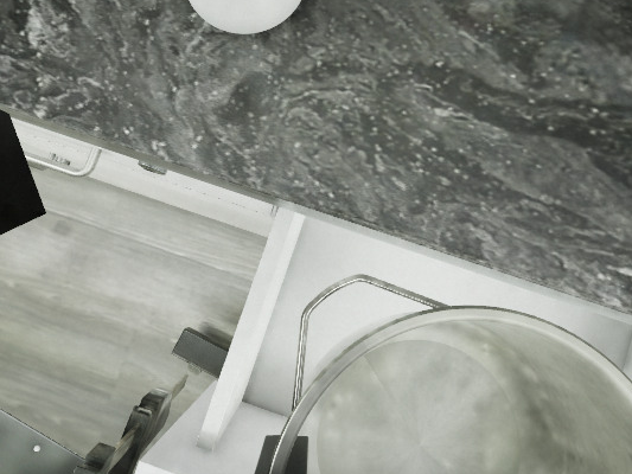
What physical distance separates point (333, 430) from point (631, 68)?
22.8cm

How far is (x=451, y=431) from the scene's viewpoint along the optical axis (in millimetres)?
159

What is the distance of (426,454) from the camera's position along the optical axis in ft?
0.516

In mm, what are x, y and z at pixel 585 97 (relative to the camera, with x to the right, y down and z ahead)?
(135, -70, 192)

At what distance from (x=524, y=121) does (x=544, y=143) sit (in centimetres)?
1.5

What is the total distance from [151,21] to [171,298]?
944 mm

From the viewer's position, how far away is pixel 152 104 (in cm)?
19.2

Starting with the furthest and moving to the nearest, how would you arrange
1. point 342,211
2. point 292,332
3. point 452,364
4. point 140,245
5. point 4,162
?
point 140,245
point 292,332
point 342,211
point 452,364
point 4,162

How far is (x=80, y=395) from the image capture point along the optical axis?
101.8 cm

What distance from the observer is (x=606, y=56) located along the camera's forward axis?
0.194 metres

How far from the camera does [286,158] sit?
0.190m

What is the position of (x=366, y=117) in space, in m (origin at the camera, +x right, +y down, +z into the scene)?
(0.026, -0.060, 0.191)

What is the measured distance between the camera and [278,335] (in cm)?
35.6

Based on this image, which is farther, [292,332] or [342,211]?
[292,332]

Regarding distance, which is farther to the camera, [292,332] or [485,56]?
[292,332]

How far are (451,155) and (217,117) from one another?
0.119 metres

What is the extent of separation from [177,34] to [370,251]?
0.240 metres

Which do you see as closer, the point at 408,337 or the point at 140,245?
the point at 408,337

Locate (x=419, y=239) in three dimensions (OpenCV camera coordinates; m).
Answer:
(0.050, 0.002, 0.186)

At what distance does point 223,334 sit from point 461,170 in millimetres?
953

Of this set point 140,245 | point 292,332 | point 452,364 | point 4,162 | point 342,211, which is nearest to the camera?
point 4,162

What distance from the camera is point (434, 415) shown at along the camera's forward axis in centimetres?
16.0

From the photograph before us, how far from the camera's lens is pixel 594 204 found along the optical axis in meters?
0.187
